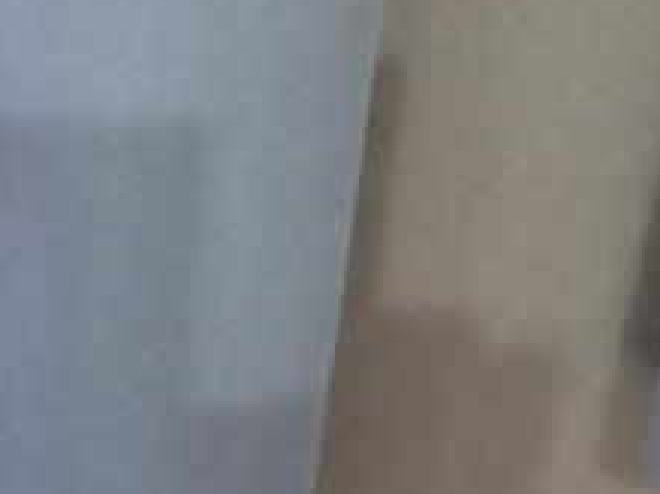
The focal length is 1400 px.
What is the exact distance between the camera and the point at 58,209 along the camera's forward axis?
13.6 cm

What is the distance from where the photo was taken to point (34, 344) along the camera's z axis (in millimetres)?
146

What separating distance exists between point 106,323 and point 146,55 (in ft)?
0.101

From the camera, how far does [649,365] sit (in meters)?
0.246

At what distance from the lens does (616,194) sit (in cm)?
22.2

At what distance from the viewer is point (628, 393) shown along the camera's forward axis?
0.248 meters

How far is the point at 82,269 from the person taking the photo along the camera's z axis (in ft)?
0.461

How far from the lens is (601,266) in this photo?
230mm

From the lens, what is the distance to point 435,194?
0.212 meters

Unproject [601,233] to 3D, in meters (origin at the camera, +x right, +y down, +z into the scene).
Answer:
(0.041, -0.002, 0.226)

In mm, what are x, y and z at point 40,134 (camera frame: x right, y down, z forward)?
(-27, -11, 132)

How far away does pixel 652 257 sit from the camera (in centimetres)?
23.2

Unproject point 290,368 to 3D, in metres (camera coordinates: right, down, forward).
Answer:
(-0.005, 0.014, 0.162)
